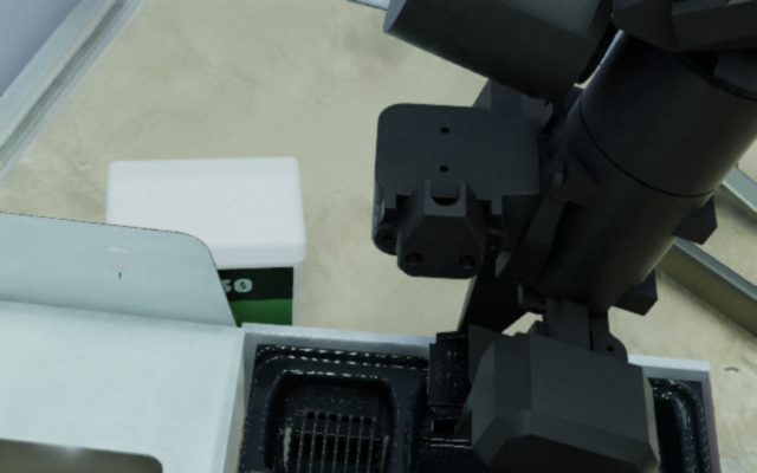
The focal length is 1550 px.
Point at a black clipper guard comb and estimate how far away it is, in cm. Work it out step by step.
Position in the image: (328, 407)
Edge pixels: (282, 428), (390, 428)
Apparent span = 390 - 282 = 108 px
Physical span ≈ 4.6 cm
Depth = focal length · physical span / apparent span = 1550 · 4.6 / 108 = 66.0 cm
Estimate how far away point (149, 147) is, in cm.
84.6
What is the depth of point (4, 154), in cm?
87.0
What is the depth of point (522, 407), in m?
0.507
